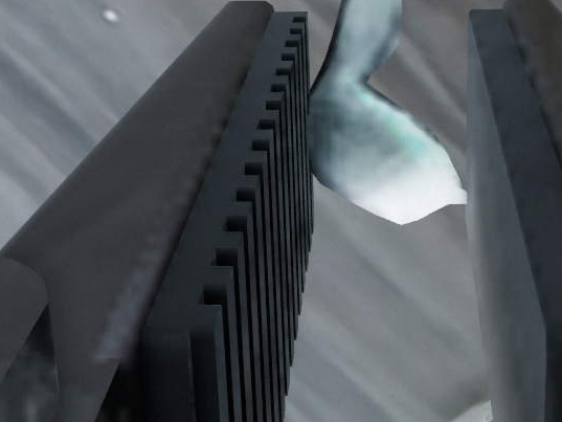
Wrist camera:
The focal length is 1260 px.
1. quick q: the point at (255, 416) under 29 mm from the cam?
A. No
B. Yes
A.
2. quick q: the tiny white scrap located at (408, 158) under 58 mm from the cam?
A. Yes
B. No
B.
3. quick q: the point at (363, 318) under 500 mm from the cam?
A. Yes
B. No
A.
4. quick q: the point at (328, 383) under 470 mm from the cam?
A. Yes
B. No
A.
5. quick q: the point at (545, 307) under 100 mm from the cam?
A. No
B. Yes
B.
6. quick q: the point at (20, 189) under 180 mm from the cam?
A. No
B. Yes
A.
